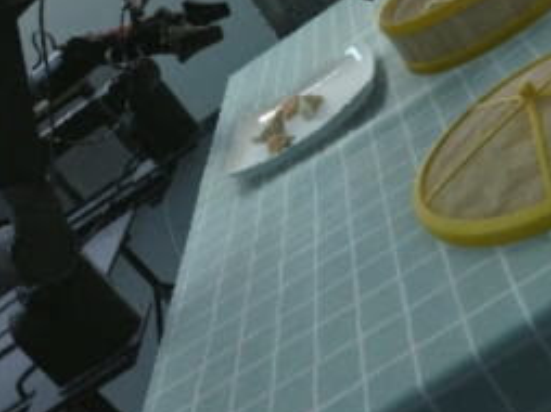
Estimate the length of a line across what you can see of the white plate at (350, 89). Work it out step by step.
Physical size ≈ 23.9 cm
Edge pixels: (225, 164), (375, 67)
Apparent size = √((375 - 225)² + (164 - 67)²) = 179 px
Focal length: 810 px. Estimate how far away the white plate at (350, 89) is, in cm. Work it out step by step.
Depth = focal length × physical size / apparent size = 810 × 23.9 / 179 = 108.2 cm
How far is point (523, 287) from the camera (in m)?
0.52
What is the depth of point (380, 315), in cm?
59.5
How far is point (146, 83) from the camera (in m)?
1.26
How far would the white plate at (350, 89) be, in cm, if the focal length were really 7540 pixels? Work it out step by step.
Depth = focal length × physical size / apparent size = 7540 × 23.9 / 179 = 1006.7 cm
